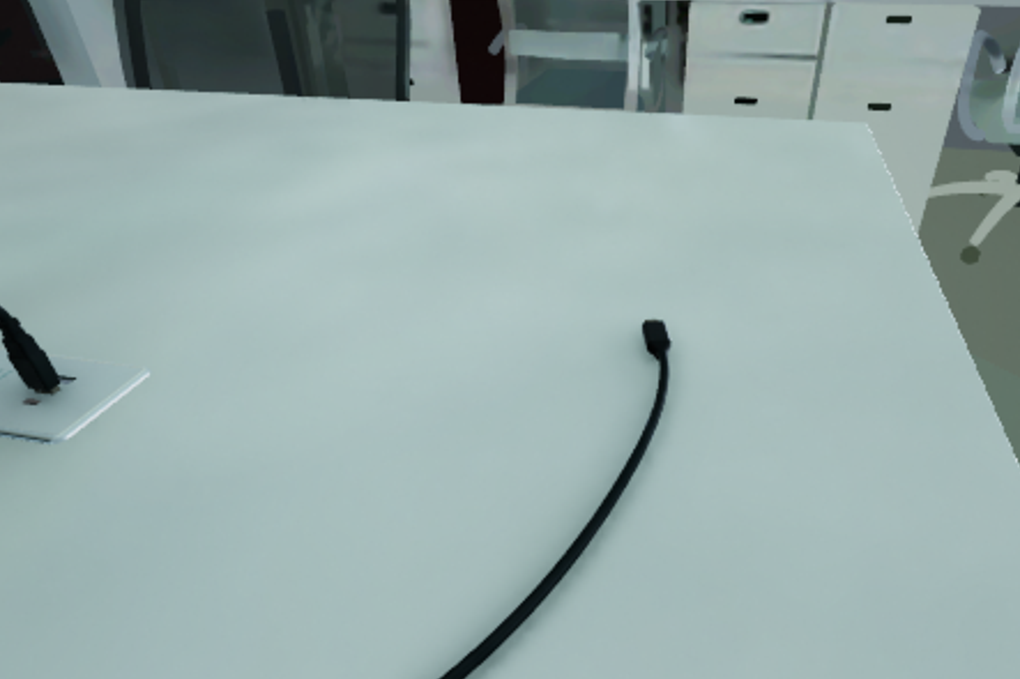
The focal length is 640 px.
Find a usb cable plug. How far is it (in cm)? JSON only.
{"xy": [28, 371], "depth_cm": 33.0}
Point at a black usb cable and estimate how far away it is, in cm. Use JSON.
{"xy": [556, 574], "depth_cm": 24.4}
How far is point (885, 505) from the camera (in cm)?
27.8
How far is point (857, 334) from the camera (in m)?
0.387
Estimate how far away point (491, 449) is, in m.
0.308
